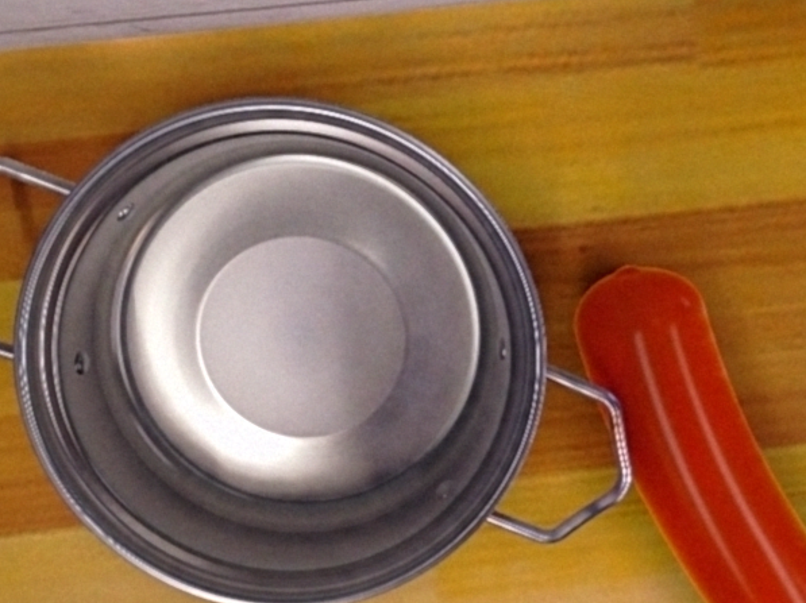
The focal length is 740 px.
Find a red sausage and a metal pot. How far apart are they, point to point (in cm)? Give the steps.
Red sausage: pixel (663, 368), depth ~ 14.6 cm
Metal pot: pixel (363, 329), depth ~ 16.8 cm
Difference in the image plane ~ 6.1 cm
Depth difference = 16.8 - 14.6 = 2.2 cm
Distance = sqrt(difference in the image plane**2 + depth difference**2) = sqrt(6.1**2 + 2.2**2) = 6.5 cm
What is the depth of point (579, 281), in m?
0.170
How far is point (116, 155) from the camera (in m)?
0.129
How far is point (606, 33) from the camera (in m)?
0.160
